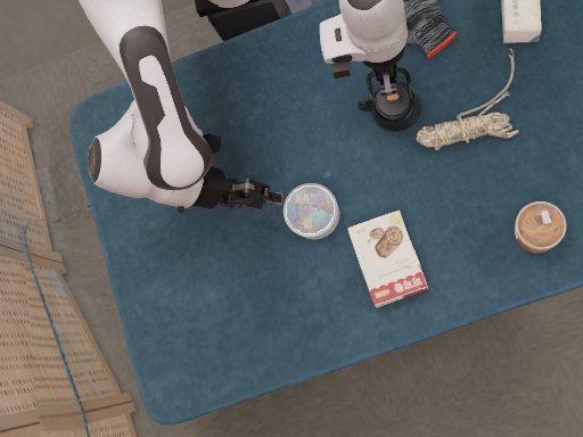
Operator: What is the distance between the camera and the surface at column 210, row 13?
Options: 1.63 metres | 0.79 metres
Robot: 1.63 metres
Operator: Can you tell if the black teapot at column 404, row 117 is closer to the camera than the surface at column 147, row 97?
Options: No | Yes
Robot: No
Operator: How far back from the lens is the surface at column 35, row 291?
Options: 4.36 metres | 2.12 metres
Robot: 2.12 metres
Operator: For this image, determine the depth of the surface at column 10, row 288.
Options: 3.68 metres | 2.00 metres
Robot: 2.00 metres
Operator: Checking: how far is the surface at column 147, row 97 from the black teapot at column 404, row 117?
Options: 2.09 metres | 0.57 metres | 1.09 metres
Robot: 0.57 metres
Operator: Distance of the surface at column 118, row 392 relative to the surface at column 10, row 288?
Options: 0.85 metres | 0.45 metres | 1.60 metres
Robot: 0.45 metres
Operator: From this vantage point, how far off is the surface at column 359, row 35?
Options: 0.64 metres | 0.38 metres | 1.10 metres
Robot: 1.10 metres
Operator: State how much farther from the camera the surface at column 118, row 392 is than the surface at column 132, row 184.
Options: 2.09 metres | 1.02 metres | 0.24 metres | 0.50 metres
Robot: 1.02 metres
